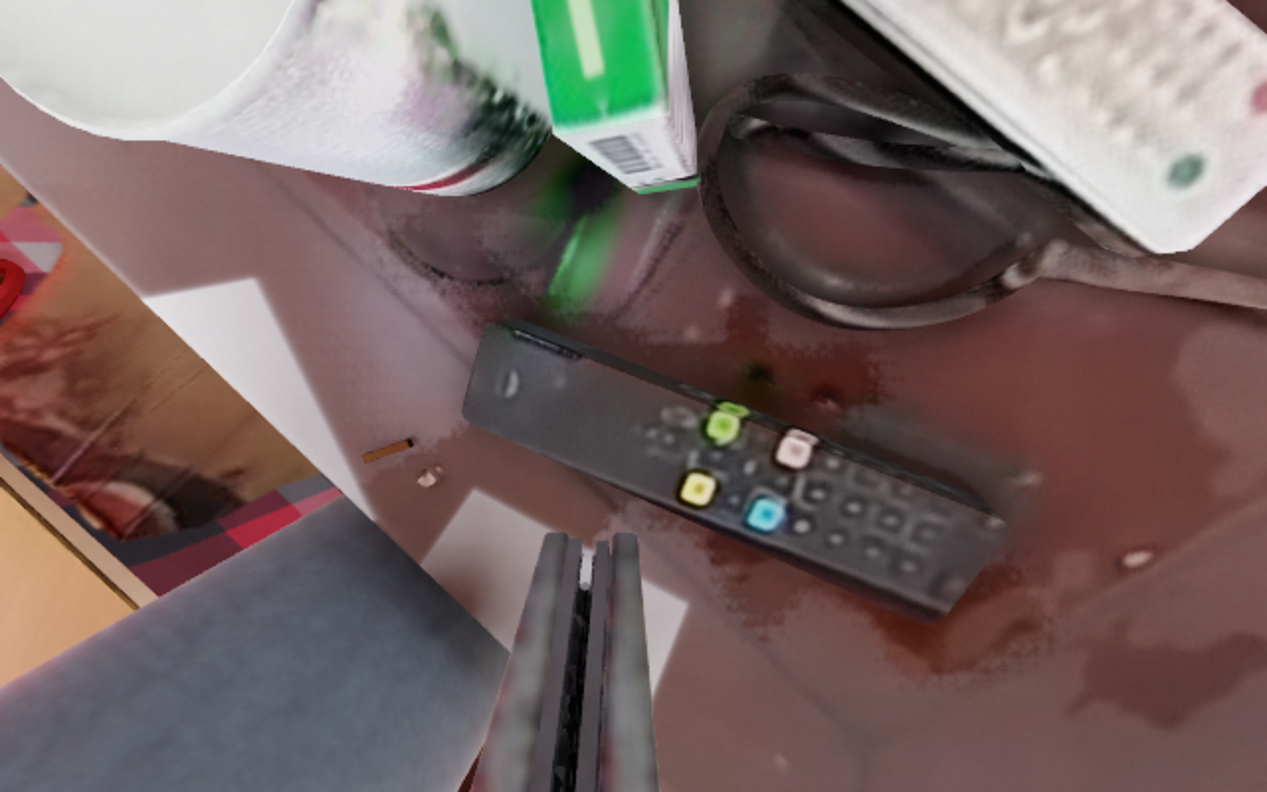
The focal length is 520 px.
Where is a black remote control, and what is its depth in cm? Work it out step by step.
Position in the image: (761, 490)
Edges: (475, 356), (978, 572)
Apparent size = sqrt((978 - 475)^2 + (572 - 356)^2) = 547 px
True size: about 17.2 cm
Distance from the camera = focal length * true size / apparent size = 520 * 17.2 / 547 = 16.4 cm
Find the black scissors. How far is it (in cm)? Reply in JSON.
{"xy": [877, 103], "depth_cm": 13.8}
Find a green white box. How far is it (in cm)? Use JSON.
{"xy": [644, 123], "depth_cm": 9.1}
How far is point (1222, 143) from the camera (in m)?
0.11
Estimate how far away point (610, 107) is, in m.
0.09
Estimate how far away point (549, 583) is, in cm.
7.5
